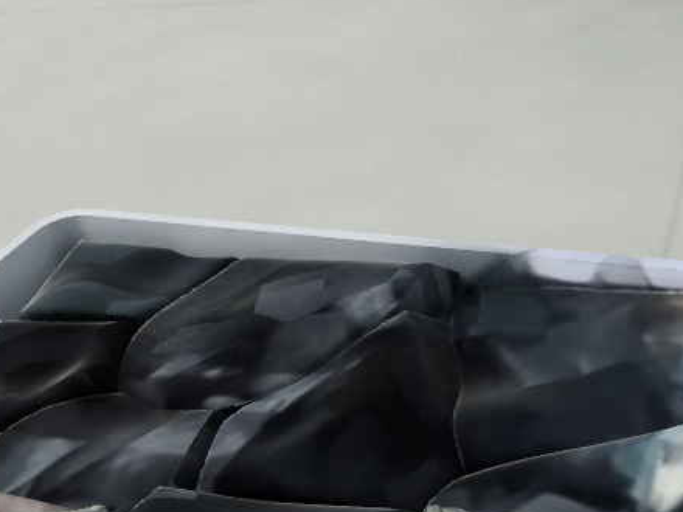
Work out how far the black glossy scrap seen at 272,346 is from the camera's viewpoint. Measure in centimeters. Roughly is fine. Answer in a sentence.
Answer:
The distance from the camera to the black glossy scrap seen at 272,346 is 52 centimeters.
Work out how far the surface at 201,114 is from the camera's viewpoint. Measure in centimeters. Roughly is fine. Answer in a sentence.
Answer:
The distance from the camera to the surface at 201,114 is 86 centimeters.
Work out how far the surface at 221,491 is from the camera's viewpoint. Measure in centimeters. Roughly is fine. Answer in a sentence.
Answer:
The distance from the camera to the surface at 221,491 is 45 centimeters.
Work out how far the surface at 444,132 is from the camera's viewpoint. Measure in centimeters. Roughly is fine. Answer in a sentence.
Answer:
The distance from the camera to the surface at 444,132 is 77 centimeters.
